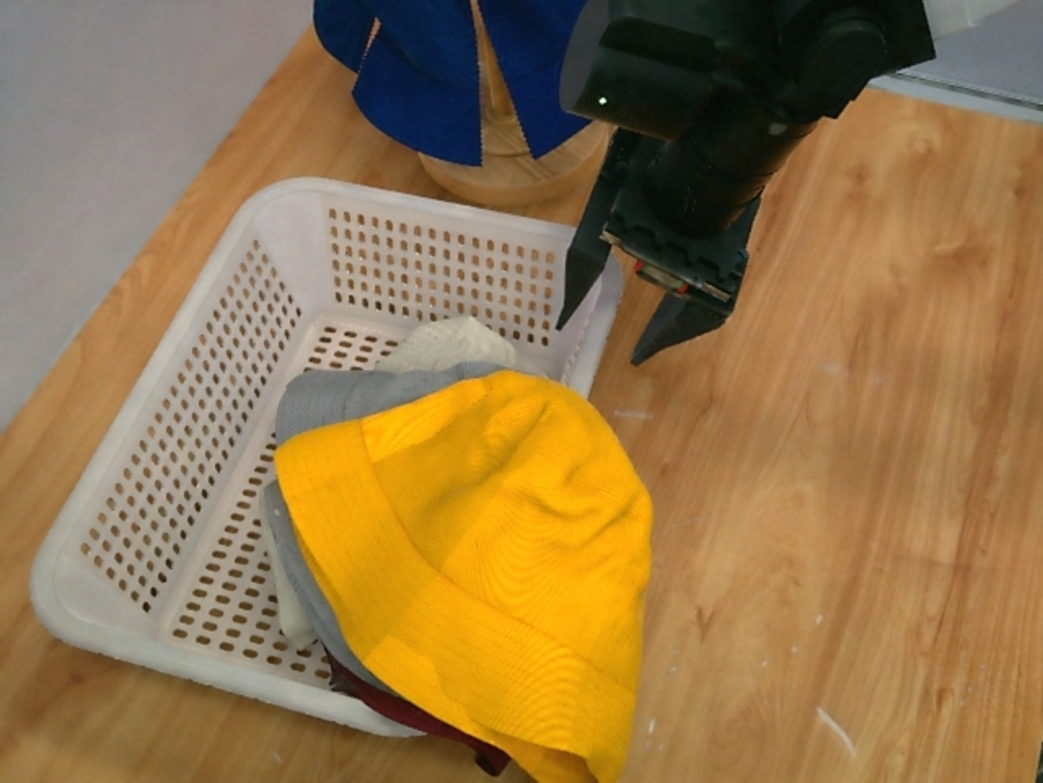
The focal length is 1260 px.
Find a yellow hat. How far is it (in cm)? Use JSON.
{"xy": [435, 540], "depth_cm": 66.9}
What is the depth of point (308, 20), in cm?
112.9
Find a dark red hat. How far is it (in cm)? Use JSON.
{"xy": [489, 762], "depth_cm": 63.6}
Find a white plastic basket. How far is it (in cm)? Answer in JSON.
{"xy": [85, 609], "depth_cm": 71.1}
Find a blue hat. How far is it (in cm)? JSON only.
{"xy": [435, 64], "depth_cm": 85.6}
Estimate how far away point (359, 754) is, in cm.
73.7
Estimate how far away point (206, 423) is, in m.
0.814
